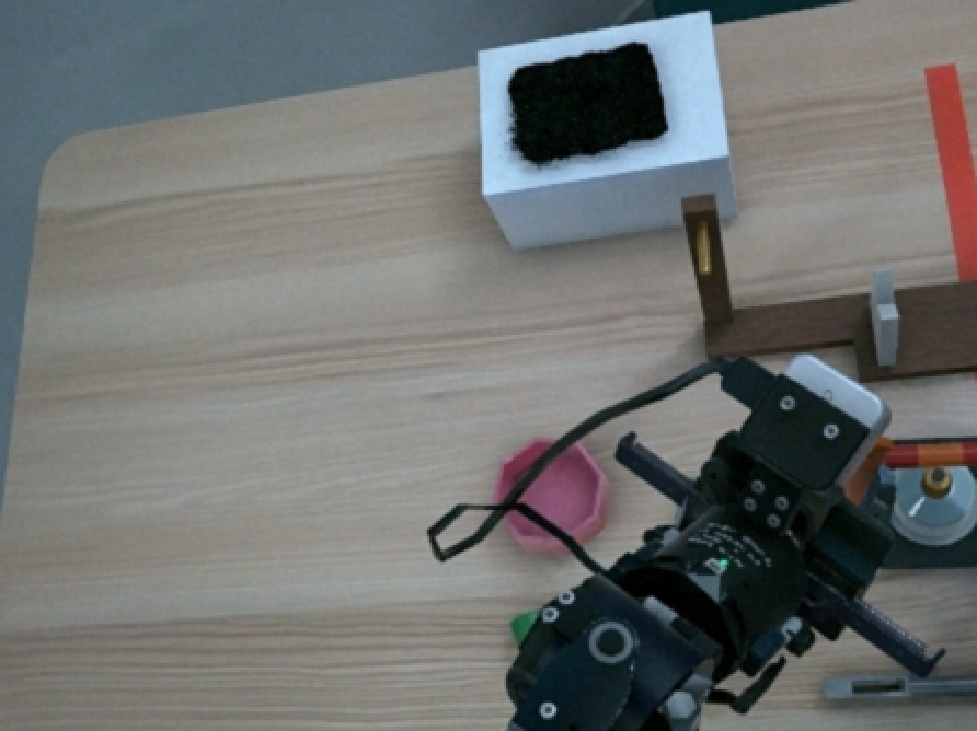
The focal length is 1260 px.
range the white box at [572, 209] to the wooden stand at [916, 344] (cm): 23
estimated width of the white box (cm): 15
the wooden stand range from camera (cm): 76
